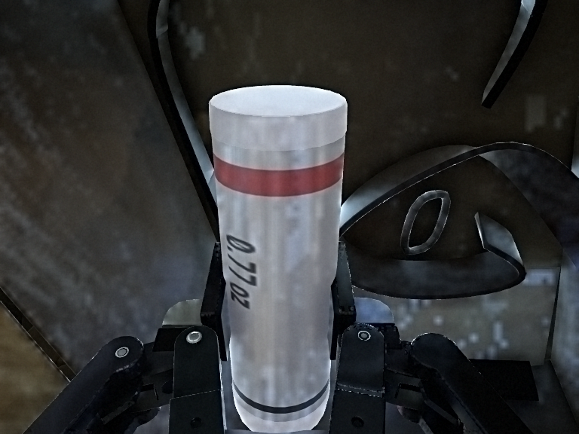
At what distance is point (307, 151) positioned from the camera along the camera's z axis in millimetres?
112

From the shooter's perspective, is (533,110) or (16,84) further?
(533,110)

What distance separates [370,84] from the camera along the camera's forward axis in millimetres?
218

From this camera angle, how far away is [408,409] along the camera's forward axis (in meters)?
0.126

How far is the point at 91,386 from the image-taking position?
0.108m

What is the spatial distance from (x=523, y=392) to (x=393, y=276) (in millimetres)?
110

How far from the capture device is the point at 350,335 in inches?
4.91

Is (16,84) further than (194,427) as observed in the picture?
Yes

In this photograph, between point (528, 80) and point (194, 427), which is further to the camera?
point (528, 80)

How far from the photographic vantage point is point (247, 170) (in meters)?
0.114

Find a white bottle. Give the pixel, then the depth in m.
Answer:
[270,349], 0.142 m

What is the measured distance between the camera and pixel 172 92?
217 millimetres

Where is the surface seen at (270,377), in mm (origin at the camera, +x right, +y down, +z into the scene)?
(-7, 55, 148)

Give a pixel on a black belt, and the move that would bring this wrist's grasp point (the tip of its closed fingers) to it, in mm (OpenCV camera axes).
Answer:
(200,161), offset (-45, -48, 70)

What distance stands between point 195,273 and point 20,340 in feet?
0.375

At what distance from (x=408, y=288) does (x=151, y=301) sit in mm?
136

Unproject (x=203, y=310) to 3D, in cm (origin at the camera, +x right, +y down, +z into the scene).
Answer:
(-2.6, 2.8, 13.1)

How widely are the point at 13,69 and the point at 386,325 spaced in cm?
15.3

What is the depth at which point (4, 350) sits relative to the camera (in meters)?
0.144
